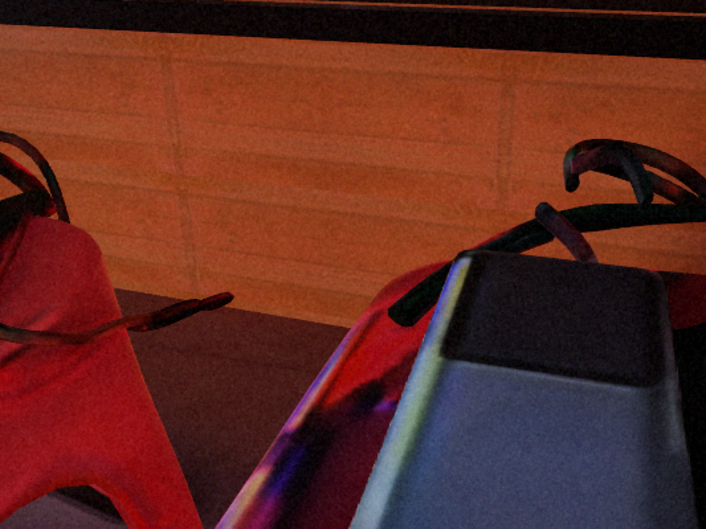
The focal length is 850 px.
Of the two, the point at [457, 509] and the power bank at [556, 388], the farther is the power bank at [556, 388].
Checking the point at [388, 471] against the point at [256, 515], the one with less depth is the point at [388, 471].
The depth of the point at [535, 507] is 140 mm.
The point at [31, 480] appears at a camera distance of 323 mm.
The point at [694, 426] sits 193 mm from the camera.
